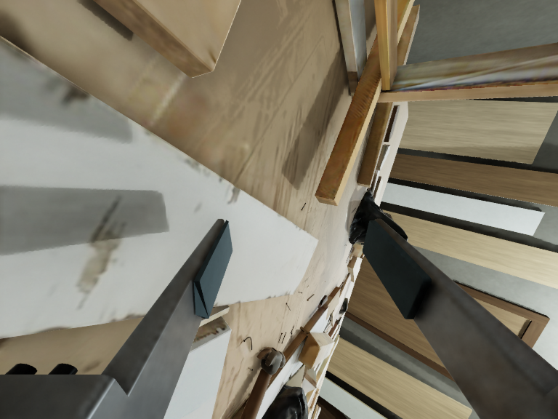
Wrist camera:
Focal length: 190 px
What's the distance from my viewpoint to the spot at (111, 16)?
About 7.9 centimeters from the camera.
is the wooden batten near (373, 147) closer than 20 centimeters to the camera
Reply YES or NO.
NO.
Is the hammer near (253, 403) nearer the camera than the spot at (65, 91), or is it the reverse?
The closer one is the spot at (65, 91).
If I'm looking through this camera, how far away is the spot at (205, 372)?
Depth: 17.1 centimeters.
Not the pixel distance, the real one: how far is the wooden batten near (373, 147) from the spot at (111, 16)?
About 48.4 centimeters, straight-line.
